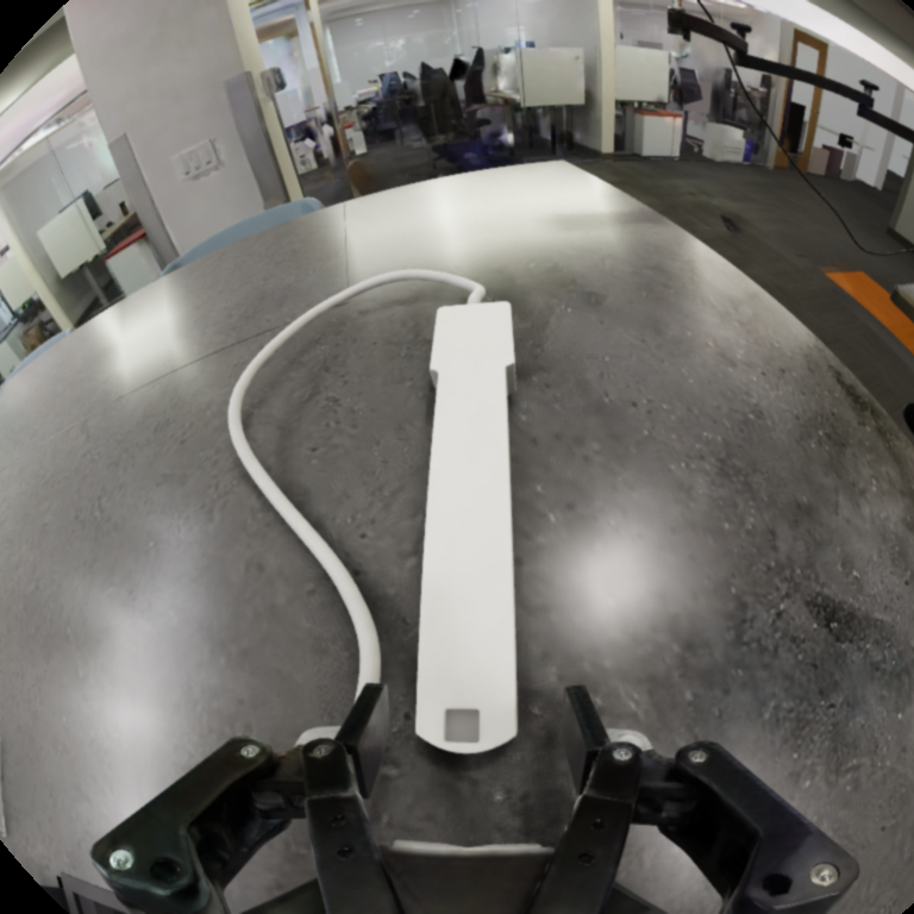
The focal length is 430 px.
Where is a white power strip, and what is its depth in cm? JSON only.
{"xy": [474, 582], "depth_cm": 16.9}
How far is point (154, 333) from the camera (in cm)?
40.7
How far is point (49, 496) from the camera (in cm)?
26.5
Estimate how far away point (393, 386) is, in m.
0.286
